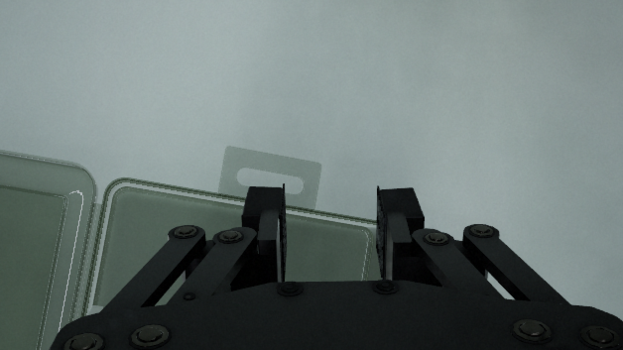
Along the viewing direction, how far away is the spot at (83, 64)? Answer: ~29.9 cm
Tell me the distance between the spot at (481, 98) and the spot at (83, 64). Answer: ~17.2 cm
Is the spot at (217, 335) farther from the camera than the spot at (410, 210)? Answer: Nope
